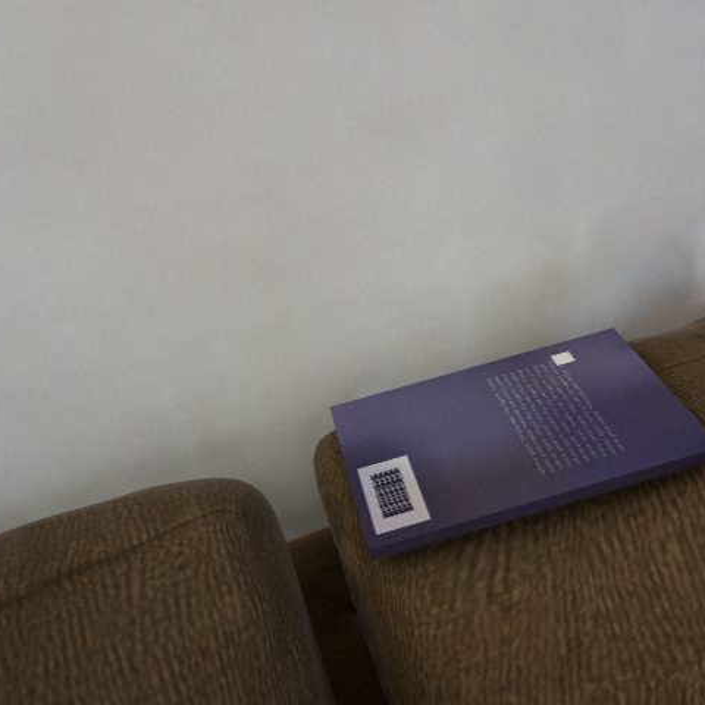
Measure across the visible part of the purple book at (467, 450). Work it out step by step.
True span ≈ 22.9 cm
Opposite edges: (351, 484), (672, 392)
Apparent span = √((672 - 351)² + (484 - 392)²) = 334 px
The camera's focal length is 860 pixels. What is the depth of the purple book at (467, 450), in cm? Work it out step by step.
Depth = focal length · true span / apparent span = 860 · 22.9 / 334 = 59.0 cm
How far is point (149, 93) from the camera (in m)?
0.642
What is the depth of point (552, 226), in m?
0.788
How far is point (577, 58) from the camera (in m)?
0.748
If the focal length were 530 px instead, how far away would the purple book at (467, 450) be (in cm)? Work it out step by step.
Depth = focal length · true span / apparent span = 530 · 22.9 / 334 = 36.3 cm
